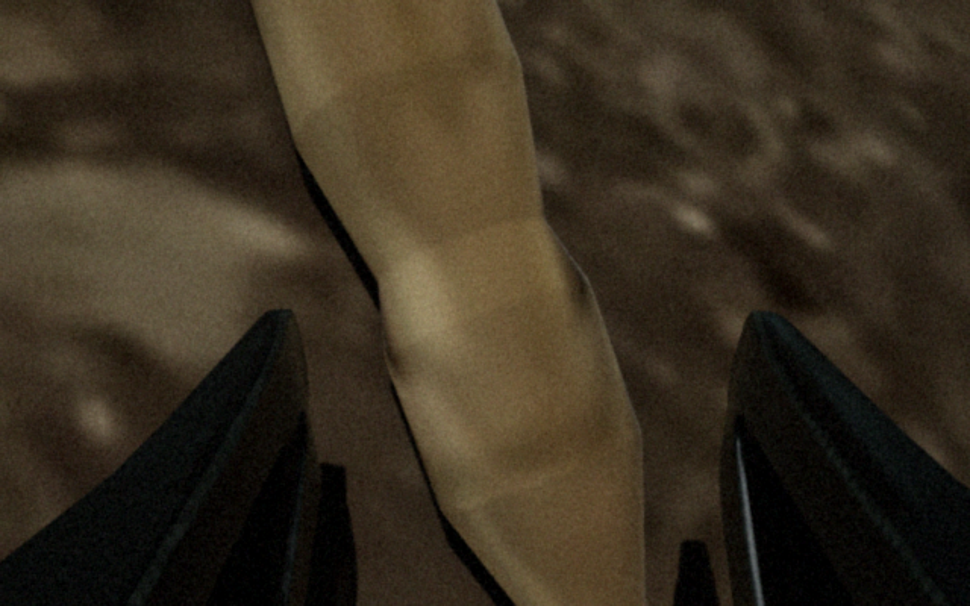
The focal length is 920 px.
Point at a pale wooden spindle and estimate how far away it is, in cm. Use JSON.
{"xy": [379, 99], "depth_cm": 12.8}
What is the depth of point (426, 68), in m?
0.13
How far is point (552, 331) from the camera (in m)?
0.13
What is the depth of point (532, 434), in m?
0.12
